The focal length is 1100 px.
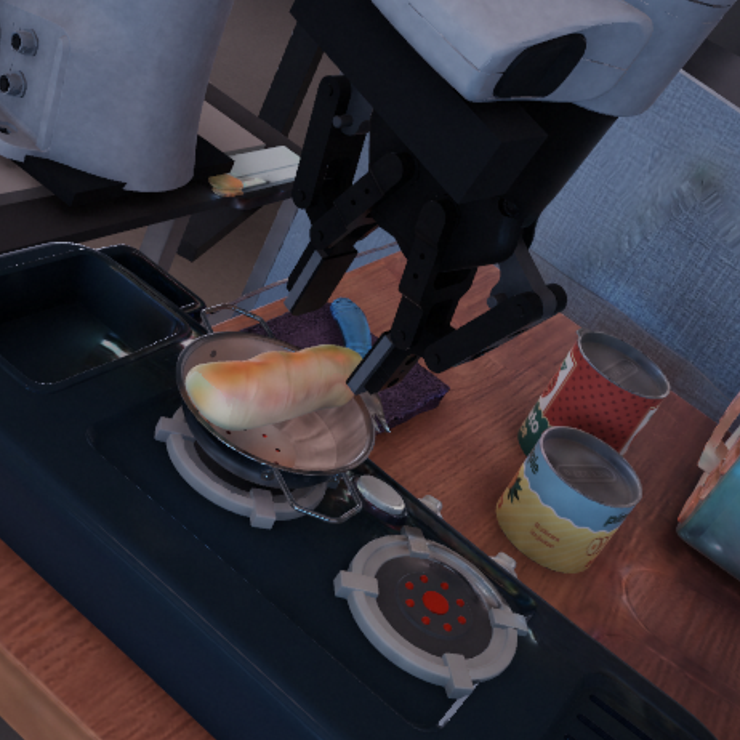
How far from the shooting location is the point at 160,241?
101.7cm

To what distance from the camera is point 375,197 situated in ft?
1.427

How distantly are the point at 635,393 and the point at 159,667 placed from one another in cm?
34.4

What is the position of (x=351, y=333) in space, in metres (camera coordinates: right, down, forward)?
(-0.011, -0.022, 0.680)

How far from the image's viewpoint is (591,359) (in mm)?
690

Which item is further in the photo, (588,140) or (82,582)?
(82,582)

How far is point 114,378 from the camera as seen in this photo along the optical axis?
51.8 centimetres

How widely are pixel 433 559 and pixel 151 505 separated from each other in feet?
0.443

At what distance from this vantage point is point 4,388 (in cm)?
48.0

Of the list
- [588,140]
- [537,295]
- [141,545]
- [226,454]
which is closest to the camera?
[588,140]

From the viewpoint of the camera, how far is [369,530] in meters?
0.516

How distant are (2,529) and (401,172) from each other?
22.7 cm

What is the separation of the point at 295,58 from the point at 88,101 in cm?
160.5

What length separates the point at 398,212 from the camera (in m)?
0.437

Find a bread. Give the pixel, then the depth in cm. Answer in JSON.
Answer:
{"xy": [209, 388], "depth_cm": 46.3}

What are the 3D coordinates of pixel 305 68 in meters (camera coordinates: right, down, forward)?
(-0.133, -0.618, 2.243)

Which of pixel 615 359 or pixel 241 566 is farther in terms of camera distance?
pixel 615 359

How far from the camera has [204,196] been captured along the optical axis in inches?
32.29
